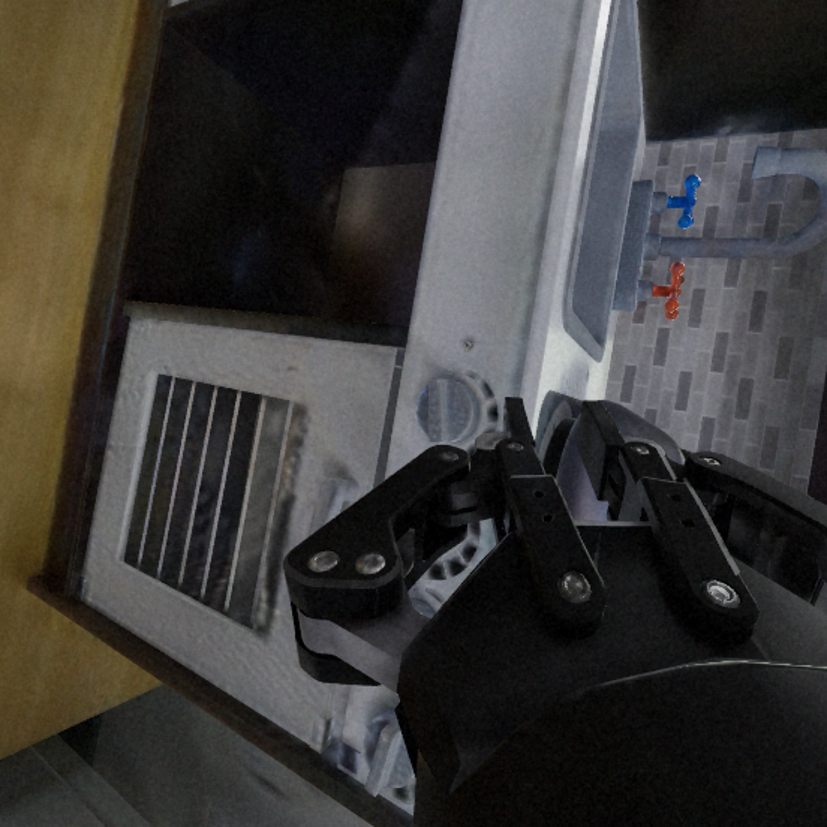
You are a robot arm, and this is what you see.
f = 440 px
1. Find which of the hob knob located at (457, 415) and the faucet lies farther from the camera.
The faucet
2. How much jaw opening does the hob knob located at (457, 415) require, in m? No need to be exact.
Approx. 0.04 m
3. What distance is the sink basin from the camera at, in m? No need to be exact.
Approx. 0.43 m
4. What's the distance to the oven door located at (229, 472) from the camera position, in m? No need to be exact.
Approx. 0.38 m
